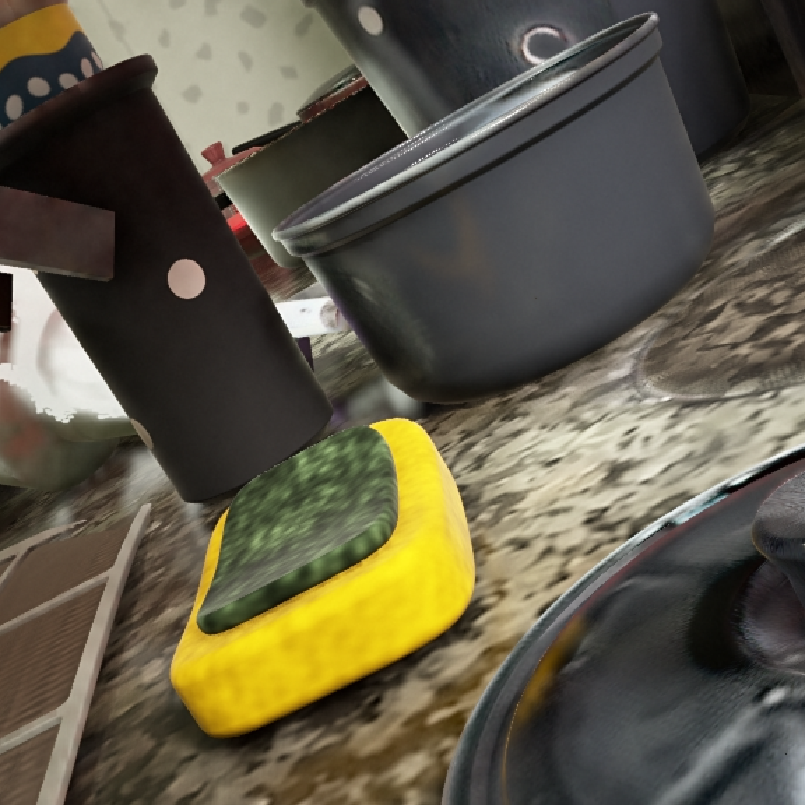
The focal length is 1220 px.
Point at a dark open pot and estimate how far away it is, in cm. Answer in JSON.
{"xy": [554, 260], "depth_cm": 33.8}
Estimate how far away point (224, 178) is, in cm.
74.7
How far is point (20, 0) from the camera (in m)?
0.39
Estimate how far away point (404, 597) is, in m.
0.23
